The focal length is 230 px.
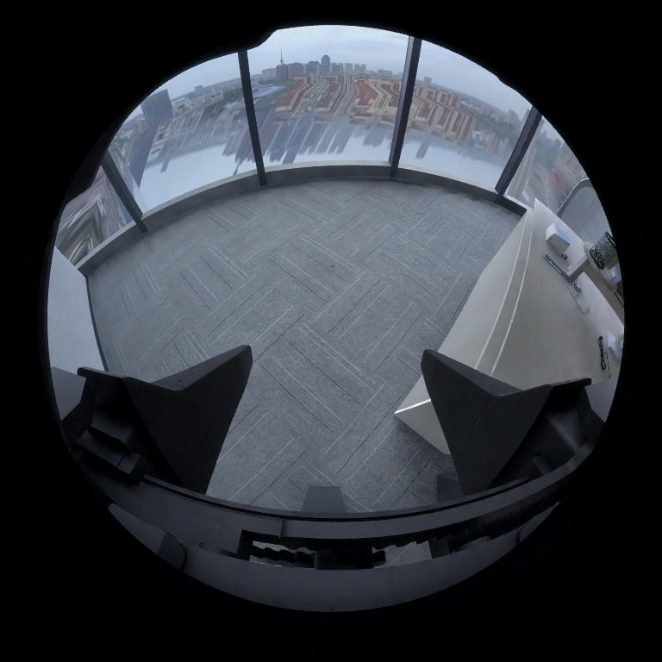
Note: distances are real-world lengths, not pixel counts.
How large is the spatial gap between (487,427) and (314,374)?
109.4 centimetres

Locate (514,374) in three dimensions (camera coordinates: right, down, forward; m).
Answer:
(0.380, 0.090, 0.375)

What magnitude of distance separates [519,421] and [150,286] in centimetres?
195.4

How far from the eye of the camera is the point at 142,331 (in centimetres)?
120.5

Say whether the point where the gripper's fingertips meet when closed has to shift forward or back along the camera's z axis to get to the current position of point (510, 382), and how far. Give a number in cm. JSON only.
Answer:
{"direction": "forward", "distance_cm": 25.5}

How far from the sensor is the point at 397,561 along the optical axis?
712mm

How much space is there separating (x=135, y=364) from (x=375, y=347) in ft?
4.854

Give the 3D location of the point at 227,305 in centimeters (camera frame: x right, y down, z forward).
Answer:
(-61.8, -15.1, 129.0)

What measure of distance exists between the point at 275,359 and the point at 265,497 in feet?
2.281

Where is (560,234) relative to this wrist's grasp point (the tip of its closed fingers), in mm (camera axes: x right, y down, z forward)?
(881, -387, 415)

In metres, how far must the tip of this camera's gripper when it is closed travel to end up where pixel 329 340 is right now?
1.095

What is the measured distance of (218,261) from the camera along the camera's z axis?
4.721ft

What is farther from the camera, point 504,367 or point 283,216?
point 283,216

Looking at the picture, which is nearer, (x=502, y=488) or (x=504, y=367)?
(x=502, y=488)

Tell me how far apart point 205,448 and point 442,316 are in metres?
1.415

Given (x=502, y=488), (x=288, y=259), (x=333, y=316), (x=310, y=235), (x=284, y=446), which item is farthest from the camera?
(x=310, y=235)

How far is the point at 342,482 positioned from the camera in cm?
91.2

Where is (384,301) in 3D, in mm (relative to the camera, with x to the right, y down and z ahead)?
(306, -172, 1318)

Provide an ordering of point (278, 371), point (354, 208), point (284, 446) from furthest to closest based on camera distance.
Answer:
1. point (354, 208)
2. point (278, 371)
3. point (284, 446)

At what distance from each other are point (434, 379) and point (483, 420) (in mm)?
35

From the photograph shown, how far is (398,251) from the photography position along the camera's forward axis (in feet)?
4.905

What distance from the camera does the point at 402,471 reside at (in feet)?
3.056

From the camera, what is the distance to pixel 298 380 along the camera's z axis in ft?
3.663

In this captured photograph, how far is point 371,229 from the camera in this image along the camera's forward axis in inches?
62.25

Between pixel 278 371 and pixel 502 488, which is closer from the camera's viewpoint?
pixel 502 488

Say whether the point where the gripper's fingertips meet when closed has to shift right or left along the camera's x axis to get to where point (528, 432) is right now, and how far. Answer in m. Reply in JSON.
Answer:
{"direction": "right", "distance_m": 0.051}

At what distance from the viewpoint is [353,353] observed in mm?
1180
